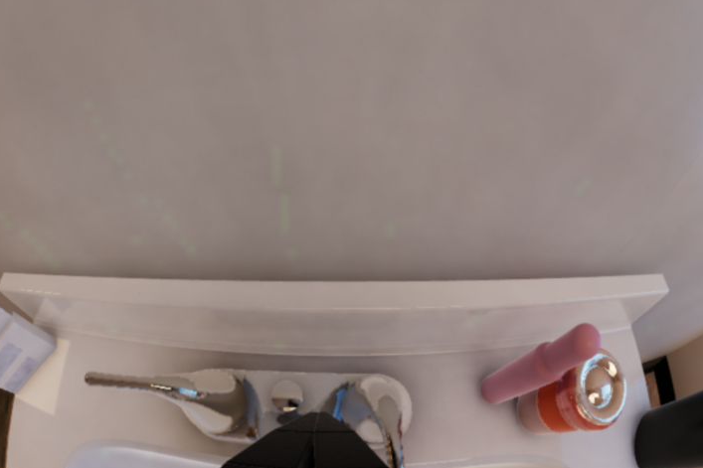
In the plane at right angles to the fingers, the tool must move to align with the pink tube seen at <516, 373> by 105 mm to the right and 2 mm up.
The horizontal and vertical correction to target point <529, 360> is 106 mm to the right and 11 mm up.
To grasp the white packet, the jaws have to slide left.
